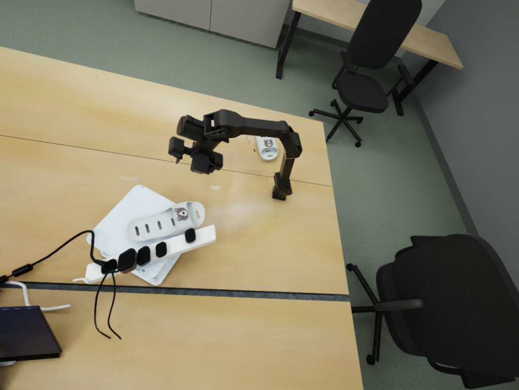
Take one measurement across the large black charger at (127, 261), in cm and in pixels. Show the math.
Actual size ≈ 6.5 cm
Edges: (127, 250), (127, 273)
Apparent size = 273 − 250 = 23 px
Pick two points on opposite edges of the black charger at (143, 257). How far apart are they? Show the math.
Actual size ≈ 5.5 cm
Edges: (143, 246), (143, 265)
Apparent size = 265 − 246 = 19 px
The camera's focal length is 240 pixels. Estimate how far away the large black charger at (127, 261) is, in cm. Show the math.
Distance from the camera = focal length × actual size / apparent size = 240 × 6.5 / 23 = 67.8 cm
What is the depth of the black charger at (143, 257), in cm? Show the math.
Distance from the camera = focal length × actual size / apparent size = 240 × 5.5 / 19 = 69.5 cm
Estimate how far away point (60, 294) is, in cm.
77.8
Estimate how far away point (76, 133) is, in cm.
105.3
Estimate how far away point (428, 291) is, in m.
1.048
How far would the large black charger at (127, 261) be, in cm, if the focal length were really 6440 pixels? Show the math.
Distance from the camera = focal length × actual size / apparent size = 6440 × 6.5 / 23 = 1820.0 cm
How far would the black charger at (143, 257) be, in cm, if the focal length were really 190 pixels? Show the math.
Distance from the camera = focal length × actual size / apparent size = 190 × 5.5 / 19 = 55.0 cm
